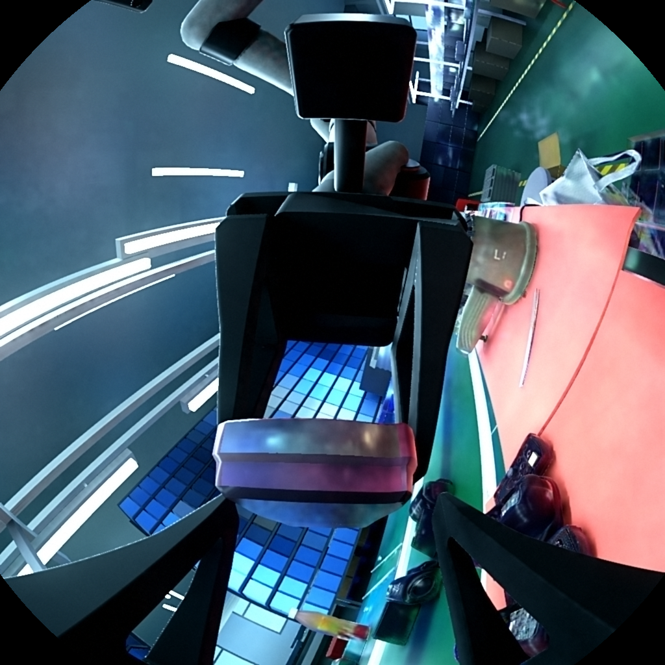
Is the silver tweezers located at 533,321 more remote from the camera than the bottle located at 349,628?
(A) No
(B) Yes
A
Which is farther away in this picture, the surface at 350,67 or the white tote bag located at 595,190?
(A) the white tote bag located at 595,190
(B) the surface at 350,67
A
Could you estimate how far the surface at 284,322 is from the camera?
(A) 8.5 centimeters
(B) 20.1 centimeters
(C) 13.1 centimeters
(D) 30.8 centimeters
C
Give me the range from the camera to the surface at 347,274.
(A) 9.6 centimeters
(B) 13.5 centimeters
B
